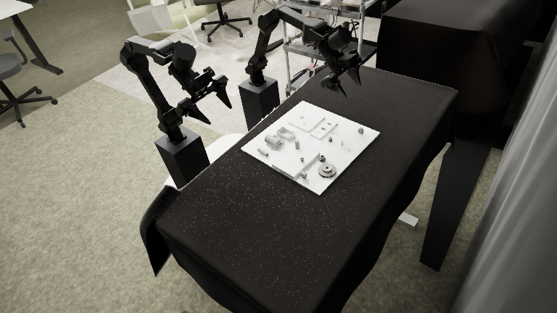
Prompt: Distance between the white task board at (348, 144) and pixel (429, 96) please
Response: 0.46 m

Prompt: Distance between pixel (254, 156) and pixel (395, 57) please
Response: 1.48 m

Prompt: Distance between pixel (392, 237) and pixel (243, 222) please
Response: 1.11 m

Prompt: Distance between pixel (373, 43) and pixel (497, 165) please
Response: 1.18 m

